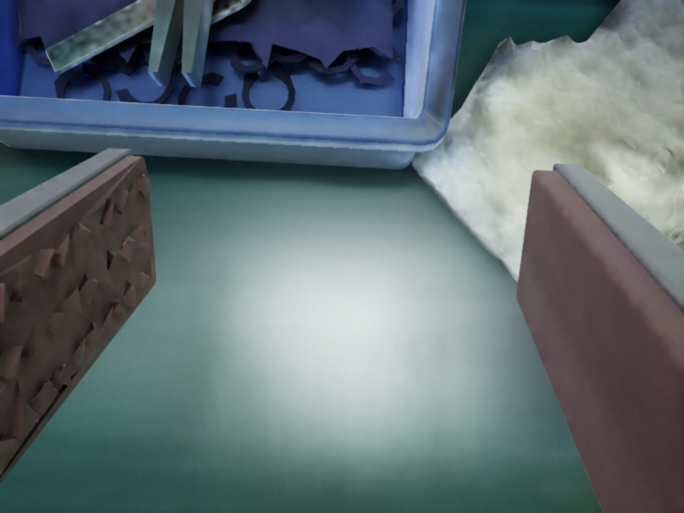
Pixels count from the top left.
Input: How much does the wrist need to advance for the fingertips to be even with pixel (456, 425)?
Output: Approximately 6.3 cm
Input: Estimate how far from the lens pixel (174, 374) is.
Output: Approximately 18.2 cm
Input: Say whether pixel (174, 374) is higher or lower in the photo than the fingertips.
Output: Lower
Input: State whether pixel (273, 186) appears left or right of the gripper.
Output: Left
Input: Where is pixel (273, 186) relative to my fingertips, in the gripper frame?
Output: Left: 2.5 cm, then down: 2.2 cm, then forward: 9.4 cm
